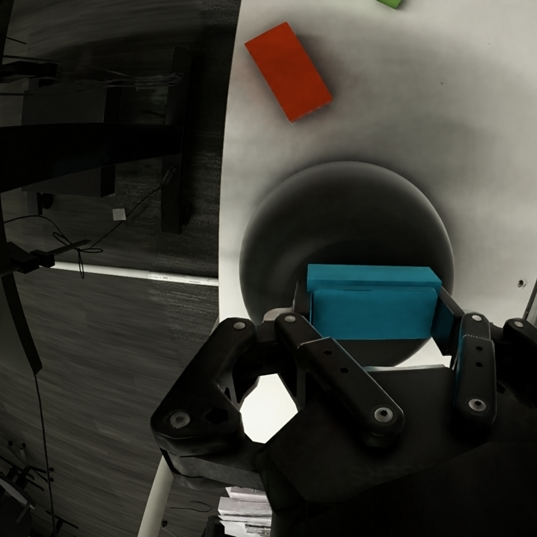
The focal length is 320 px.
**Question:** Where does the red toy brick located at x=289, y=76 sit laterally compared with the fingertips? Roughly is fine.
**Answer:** left by 4 centimeters

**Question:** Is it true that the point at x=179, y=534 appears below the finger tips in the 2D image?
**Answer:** yes

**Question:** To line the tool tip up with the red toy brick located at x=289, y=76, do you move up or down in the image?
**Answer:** up

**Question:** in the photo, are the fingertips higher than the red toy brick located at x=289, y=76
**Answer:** no

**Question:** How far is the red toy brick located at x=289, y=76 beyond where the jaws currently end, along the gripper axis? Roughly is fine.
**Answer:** 6 centimeters

